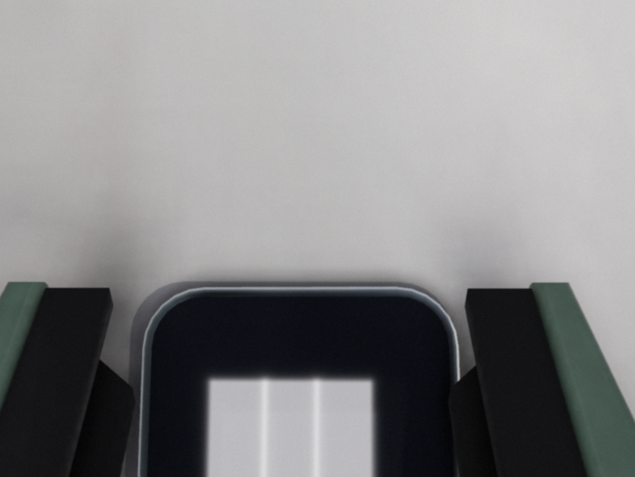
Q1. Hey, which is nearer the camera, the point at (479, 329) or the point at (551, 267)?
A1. the point at (479, 329)

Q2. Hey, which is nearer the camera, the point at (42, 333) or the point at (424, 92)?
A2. the point at (42, 333)

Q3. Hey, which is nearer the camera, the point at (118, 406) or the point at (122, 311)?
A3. the point at (118, 406)

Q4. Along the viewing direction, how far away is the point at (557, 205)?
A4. about 0.139 meters

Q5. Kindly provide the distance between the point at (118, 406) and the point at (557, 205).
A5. about 0.080 meters

